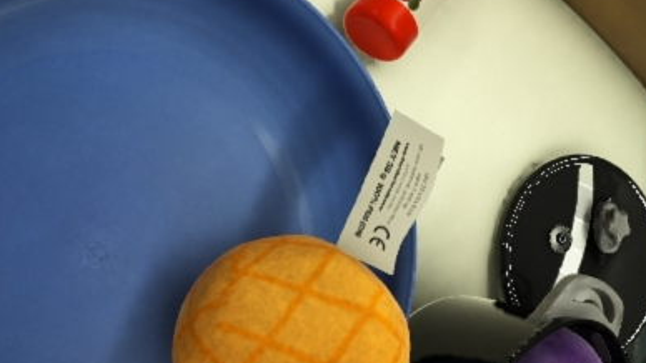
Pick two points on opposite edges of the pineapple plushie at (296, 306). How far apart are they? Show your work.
Real size ≈ 7.2 cm
Edges: (191, 289), (407, 325)
Size in pixels = √((407 − 191)² + (325 − 289)²) = 219 px
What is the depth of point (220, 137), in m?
0.217
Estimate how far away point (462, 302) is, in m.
0.238
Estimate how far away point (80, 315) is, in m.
0.205
